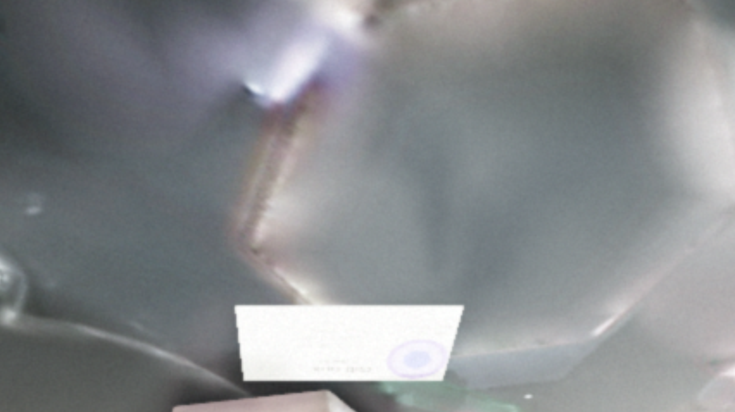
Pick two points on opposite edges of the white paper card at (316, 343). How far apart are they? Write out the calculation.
Actual span ≈ 9.2 cm
Endpoints: (239, 343), (452, 343)
Span in pixels = 452 − 239 = 213 px
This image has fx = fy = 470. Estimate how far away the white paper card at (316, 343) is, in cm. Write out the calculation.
Depth = focal length × actual span ÷ span in pixels = 470 × 9.2 ÷ 213 = 20.3 cm
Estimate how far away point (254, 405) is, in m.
0.225
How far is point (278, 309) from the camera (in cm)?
19.1
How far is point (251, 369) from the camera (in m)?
0.214
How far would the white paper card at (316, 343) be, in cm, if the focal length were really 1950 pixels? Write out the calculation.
Depth = focal length × actual span ÷ span in pixels = 1950 × 9.2 ÷ 213 = 84.2 cm
